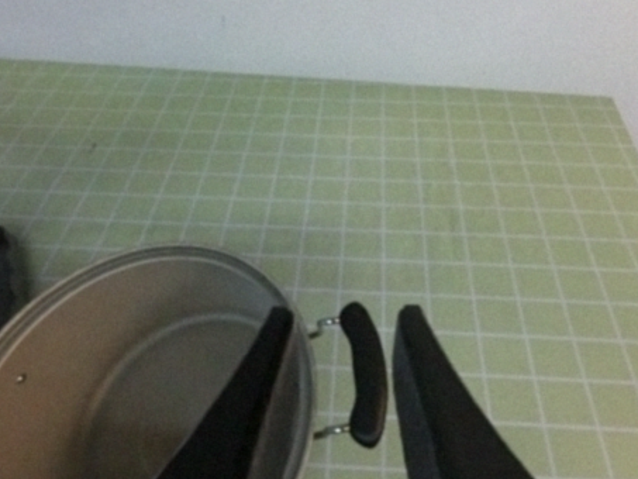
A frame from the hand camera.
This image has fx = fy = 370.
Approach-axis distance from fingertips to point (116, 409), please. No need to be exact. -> 13 centimetres ahead.
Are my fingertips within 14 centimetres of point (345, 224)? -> No.
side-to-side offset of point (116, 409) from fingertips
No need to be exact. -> About 21 centimetres left.
